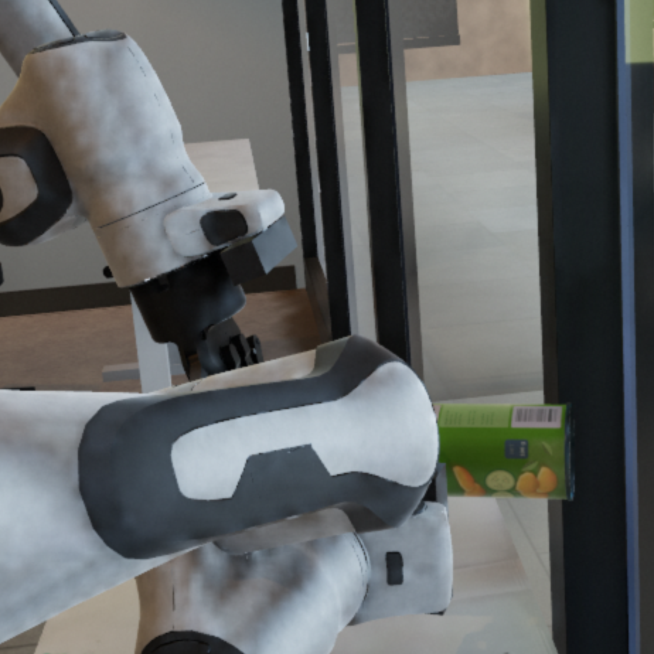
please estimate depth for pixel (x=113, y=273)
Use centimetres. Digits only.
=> 90.6
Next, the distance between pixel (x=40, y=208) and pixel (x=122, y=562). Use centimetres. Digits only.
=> 46.7
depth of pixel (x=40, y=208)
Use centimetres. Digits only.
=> 89.2
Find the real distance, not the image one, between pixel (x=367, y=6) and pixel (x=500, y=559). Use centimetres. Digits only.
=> 137.6
